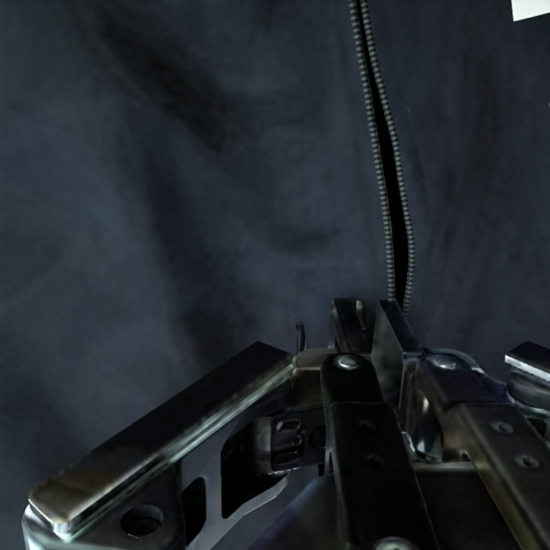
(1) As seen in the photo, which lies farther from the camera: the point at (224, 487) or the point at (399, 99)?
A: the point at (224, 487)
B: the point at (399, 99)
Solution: B
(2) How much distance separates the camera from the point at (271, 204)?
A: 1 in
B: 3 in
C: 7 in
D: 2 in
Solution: C
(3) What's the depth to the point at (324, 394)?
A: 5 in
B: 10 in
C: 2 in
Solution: A
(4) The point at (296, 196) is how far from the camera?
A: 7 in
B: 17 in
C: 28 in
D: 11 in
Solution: A
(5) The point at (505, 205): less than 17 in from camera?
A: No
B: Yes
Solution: B
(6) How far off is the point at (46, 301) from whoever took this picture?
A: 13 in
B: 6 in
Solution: B
